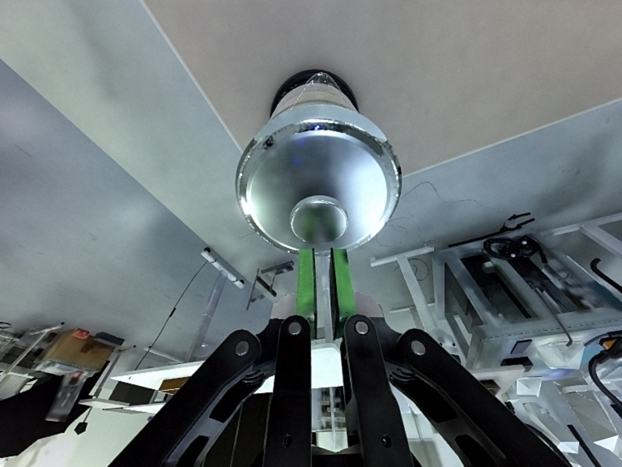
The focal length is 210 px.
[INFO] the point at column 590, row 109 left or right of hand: Right
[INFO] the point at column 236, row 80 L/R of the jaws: Left
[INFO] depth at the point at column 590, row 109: 233 millimeters
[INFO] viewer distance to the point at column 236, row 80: 215 millimeters
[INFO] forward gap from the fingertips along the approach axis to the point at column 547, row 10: 190 millimeters
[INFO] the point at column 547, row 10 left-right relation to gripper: Right
